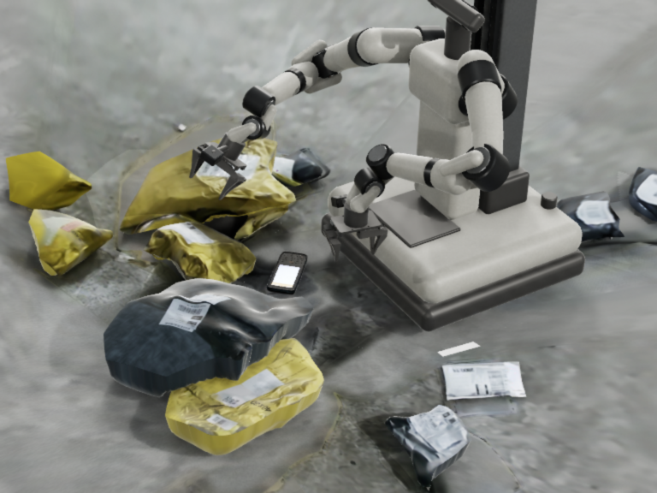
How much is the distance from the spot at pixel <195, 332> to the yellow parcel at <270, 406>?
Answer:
0.25 meters
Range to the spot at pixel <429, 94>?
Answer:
3.72 meters
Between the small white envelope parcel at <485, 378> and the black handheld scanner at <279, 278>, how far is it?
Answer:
0.61 meters
